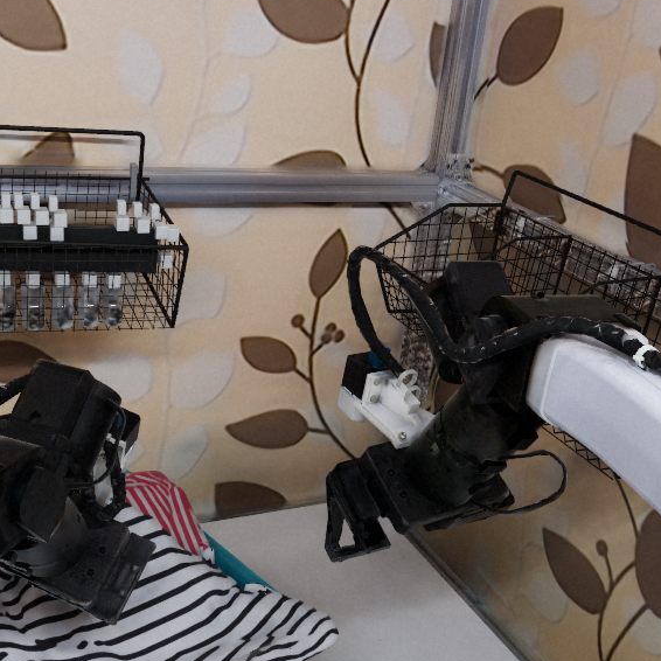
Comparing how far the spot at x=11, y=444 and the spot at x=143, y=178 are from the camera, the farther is the spot at x=143, y=178.
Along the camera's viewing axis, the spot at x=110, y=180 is 0.994 m out.
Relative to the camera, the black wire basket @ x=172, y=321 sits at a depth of 0.928 m.
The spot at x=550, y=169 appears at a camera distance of 1.040 m.
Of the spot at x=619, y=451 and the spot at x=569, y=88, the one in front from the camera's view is the spot at x=619, y=451.
